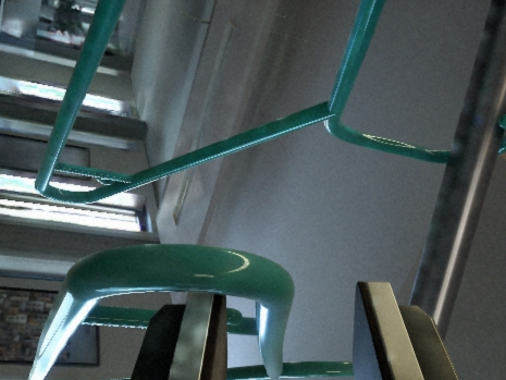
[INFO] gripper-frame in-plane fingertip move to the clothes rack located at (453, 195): Right by 9.5 cm and down by 6.3 cm
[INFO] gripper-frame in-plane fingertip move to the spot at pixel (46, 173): Left by 14.6 cm and down by 7.0 cm
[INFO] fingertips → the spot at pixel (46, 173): 29.4 cm
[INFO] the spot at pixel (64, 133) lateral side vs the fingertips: Left
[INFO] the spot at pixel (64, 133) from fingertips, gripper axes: Left by 11.6 cm, down by 2.9 cm and forward by 20.4 cm
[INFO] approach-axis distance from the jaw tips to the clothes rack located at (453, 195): 19.6 cm
